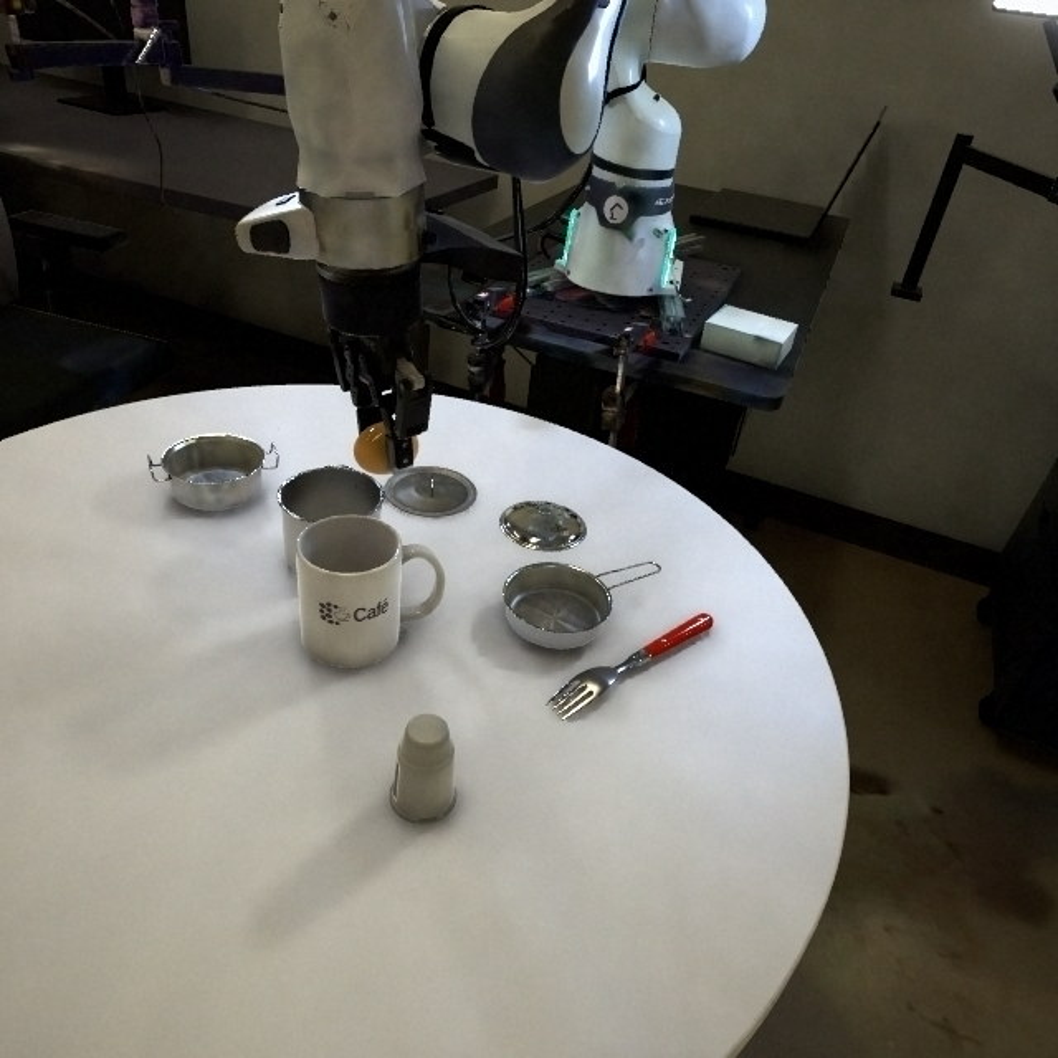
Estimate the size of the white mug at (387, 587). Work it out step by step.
Real size ≈ 12.1 cm
Edge pixels: (299, 594), (446, 584)
Apparent size = √((446 - 299)² + (594 - 584)²) = 147 px
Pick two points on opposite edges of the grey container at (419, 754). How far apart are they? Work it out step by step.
Real size ≈ 3.9 cm
Edge pixels: (395, 769), (454, 769)
Apparent size = 454 - 395 = 59 px
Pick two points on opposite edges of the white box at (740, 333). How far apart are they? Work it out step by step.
Real size ≈ 12.4 cm
Edge pixels: (704, 324), (791, 348)
Apparent size = √((791 - 704)² + (348 - 324)²) = 90 px
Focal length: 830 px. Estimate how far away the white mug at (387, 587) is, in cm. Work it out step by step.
Depth = focal length · real size / apparent size = 830 · 12.1 / 147 = 68.3 cm
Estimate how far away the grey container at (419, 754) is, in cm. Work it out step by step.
Depth = focal length · real size / apparent size = 830 · 3.9 / 59 = 54.9 cm
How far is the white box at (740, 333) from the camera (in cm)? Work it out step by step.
Depth = focal length · real size / apparent size = 830 · 12.4 / 90 = 114.4 cm
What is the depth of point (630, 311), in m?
1.180
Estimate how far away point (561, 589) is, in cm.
79.3
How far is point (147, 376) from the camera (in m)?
1.628
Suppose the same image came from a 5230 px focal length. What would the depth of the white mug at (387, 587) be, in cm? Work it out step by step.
Depth = focal length · real size / apparent size = 5230 · 12.1 / 147 = 430.5 cm
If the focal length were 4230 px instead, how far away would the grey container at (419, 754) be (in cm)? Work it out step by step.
Depth = focal length · real size / apparent size = 4230 · 3.9 / 59 = 279.6 cm
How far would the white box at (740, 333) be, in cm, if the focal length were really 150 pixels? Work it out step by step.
Depth = focal length · real size / apparent size = 150 · 12.4 / 90 = 20.7 cm
